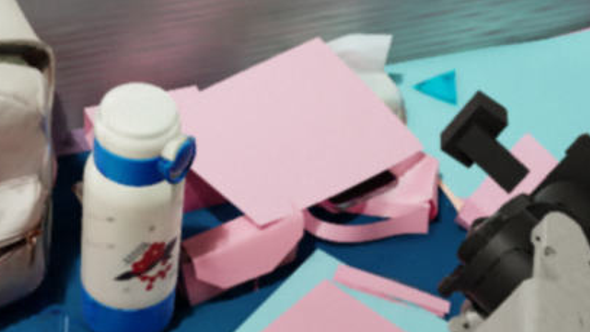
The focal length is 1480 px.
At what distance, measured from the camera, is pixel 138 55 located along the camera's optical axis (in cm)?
131.2

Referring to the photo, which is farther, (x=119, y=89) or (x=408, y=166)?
(x=408, y=166)

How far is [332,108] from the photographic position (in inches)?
51.46

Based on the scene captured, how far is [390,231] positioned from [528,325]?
1.698 feet

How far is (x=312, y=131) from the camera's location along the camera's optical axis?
4.210 feet

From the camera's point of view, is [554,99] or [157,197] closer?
[157,197]

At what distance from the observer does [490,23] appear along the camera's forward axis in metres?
1.480

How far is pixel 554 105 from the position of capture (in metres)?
1.446

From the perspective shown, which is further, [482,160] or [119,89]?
[119,89]

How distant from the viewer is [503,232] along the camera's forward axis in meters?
0.835

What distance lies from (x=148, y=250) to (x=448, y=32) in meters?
0.494

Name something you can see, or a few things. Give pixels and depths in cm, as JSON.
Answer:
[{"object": "light blue paper sheet", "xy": [305, 274], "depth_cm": 124.2}, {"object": "pink paper sheet", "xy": [341, 141], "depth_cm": 128.7}, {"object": "white water bottle", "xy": [125, 251], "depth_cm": 108.7}]

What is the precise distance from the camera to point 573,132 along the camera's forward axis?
1418 millimetres

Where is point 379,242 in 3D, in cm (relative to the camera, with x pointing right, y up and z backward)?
(7.3, -6.7, -128.4)

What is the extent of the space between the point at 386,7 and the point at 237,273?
34.3 cm

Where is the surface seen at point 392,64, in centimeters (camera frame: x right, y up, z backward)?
(9.6, 10.0, -146.0)

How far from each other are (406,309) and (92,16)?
36.2cm

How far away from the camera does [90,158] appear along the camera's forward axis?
107.2cm
